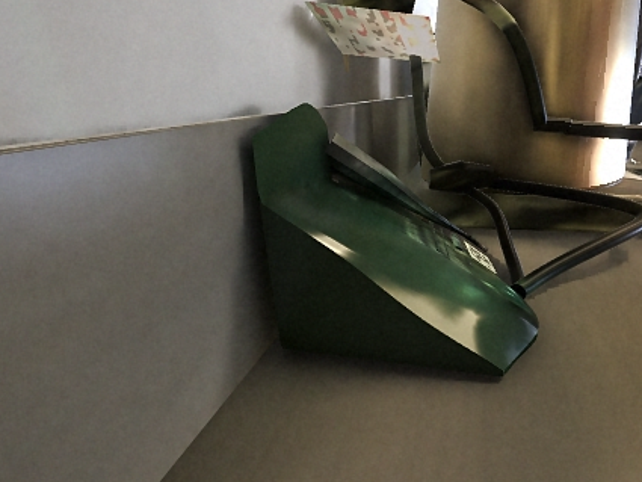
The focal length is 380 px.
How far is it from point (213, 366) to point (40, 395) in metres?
0.061

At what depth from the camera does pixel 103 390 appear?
0.301 feet

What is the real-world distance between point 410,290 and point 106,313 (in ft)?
0.341

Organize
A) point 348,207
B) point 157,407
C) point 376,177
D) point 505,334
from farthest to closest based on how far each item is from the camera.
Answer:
1. point 376,177
2. point 348,207
3. point 505,334
4. point 157,407

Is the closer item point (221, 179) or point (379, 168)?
point (221, 179)

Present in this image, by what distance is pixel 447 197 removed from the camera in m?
0.307

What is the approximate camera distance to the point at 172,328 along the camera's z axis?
0.113 m

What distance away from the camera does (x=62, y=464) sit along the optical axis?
3.26 inches

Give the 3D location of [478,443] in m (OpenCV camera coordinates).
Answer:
(0.048, 0.062, 0.120)

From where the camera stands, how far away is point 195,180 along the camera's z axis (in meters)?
0.119

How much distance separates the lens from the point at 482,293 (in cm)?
16.4

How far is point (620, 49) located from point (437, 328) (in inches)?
9.97

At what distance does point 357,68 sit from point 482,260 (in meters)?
0.212

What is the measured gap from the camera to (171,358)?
4.46 inches

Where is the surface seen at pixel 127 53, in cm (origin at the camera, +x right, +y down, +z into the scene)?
(-5.9, -5.7, 11.4)

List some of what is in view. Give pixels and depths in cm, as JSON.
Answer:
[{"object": "dark green bag", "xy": [357, 257], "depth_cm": 14.7}]

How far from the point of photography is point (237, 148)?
0.457 ft

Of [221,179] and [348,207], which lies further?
[348,207]
